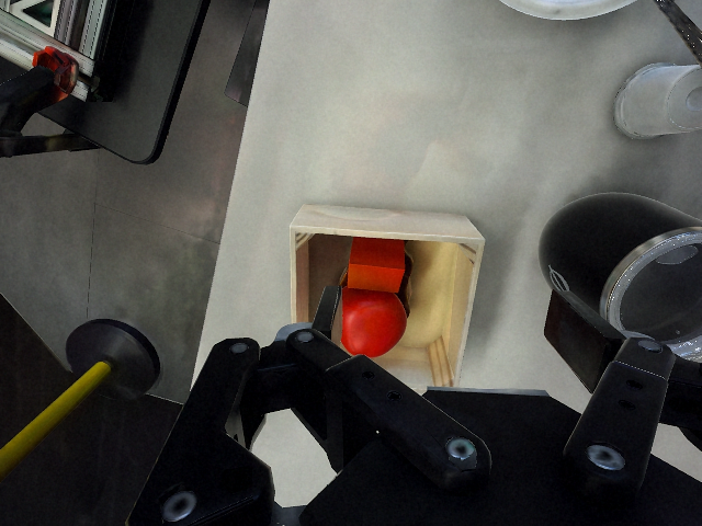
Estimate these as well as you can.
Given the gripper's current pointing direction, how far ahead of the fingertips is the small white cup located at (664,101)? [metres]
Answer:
0.104 metres ahead.
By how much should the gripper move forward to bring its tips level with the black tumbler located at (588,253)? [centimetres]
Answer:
Around 6.7 centimetres to go.
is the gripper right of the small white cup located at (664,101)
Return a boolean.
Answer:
False
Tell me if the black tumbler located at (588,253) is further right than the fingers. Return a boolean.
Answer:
True
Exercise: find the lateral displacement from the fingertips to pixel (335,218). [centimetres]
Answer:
That's 5.7 centimetres to the left.
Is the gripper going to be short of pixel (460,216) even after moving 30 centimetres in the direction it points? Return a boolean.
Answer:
False
